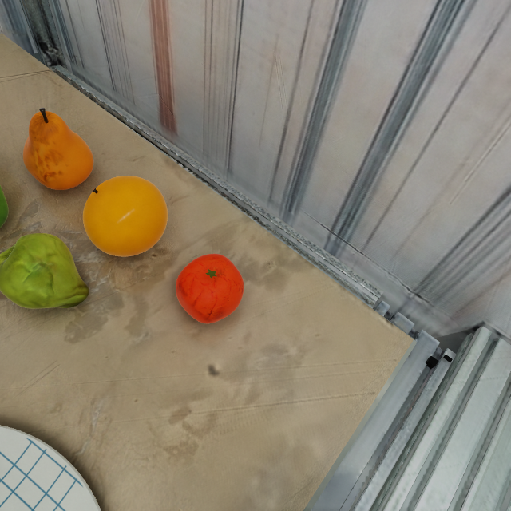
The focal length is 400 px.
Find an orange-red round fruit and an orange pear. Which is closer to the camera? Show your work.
Orange-red round fruit: at (220, 283), depth ≈ 34.6 cm
Orange pear: at (62, 151), depth ≈ 39.9 cm
Compare the depths: 34.6 < 39.9
Closer: orange-red round fruit
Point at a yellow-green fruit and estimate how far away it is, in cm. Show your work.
Location: (45, 264)
Opposite edges: (44, 233), (44, 307)
Span in pixels = 307 - 233 = 74 px
Physical span ≈ 6.6 cm
Distance = focal length * physical span / span in pixels = 400 * 6.6 / 74 = 35.7 cm
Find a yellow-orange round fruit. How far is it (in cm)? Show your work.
Location: (110, 224)
Opposite edges: (83, 216), (167, 216)
Span in pixels = 167 - 83 = 84 px
Physical span ≈ 7.5 cm
Distance = focal length * physical span / span in pixels = 400 * 7.5 / 84 = 35.7 cm
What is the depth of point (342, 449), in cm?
33.2
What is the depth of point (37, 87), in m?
0.535
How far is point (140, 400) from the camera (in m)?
0.335
